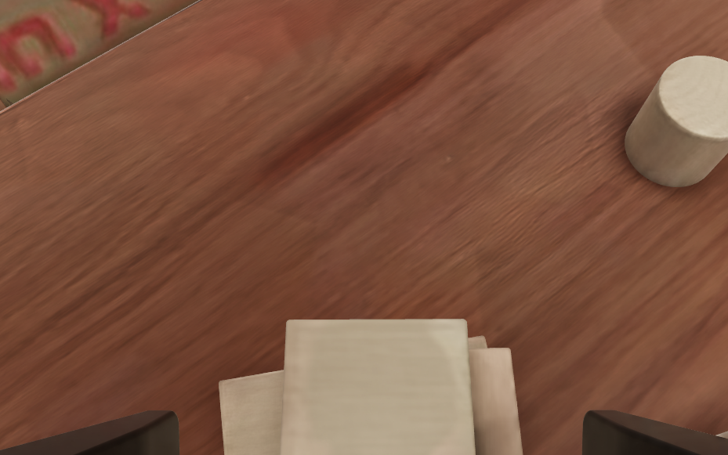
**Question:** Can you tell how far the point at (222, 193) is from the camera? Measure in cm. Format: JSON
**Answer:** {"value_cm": 21.7}

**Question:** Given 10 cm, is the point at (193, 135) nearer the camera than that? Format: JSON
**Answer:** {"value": false}

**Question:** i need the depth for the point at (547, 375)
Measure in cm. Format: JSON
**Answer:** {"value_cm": 19.0}

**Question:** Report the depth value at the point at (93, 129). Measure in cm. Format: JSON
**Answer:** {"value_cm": 22.7}

